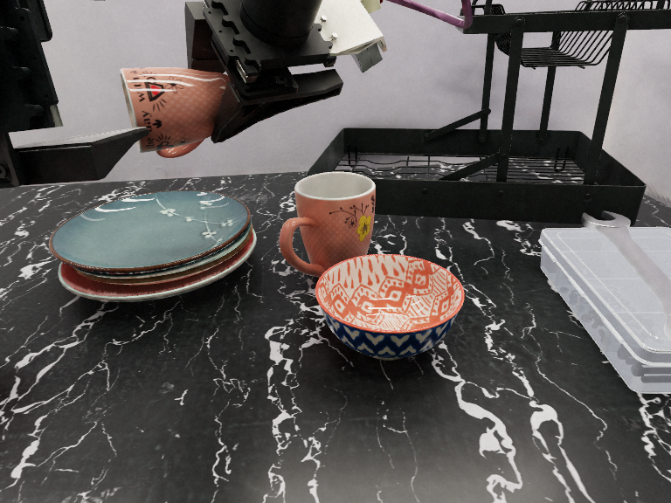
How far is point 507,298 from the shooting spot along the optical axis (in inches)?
17.25

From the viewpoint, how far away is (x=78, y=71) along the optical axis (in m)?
0.75

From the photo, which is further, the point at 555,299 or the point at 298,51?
the point at 555,299

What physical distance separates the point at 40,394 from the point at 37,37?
0.858ft

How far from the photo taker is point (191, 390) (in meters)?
0.34

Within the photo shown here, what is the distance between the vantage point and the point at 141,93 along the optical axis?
0.34 m

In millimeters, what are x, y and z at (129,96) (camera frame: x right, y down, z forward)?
(-159, -120, 338)

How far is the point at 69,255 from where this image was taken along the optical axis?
44.0 cm

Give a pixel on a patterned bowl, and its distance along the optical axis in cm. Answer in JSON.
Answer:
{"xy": [407, 308], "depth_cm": 39.7}

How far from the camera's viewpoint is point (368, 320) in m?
0.39

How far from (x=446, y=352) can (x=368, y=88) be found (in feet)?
1.85

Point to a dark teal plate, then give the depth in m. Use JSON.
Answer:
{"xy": [191, 221], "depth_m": 0.542}

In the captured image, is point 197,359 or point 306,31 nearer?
point 306,31

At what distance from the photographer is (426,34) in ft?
2.47

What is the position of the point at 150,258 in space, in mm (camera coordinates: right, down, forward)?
(-193, 8, 457)

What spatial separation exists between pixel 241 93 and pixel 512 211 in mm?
365

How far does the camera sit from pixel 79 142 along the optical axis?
279mm

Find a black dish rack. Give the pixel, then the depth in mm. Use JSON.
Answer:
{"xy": [460, 198], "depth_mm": 549}

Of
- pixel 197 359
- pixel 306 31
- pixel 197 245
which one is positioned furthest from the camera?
pixel 197 245

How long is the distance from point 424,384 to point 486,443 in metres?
0.06
